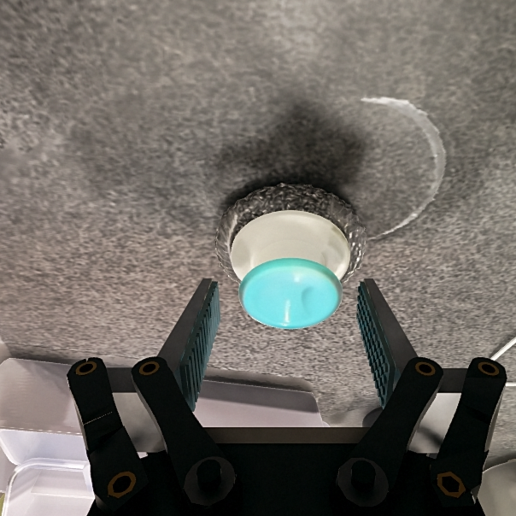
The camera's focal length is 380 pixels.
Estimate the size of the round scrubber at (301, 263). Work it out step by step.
Actual size ≈ 7.7 cm
Opposite edges: (259, 189), (331, 316)
Size in the image = √((331 − 259)² + (316 − 189)²) = 146 px
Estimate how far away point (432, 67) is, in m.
0.169
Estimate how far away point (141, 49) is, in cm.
16.4
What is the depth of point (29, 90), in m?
0.175
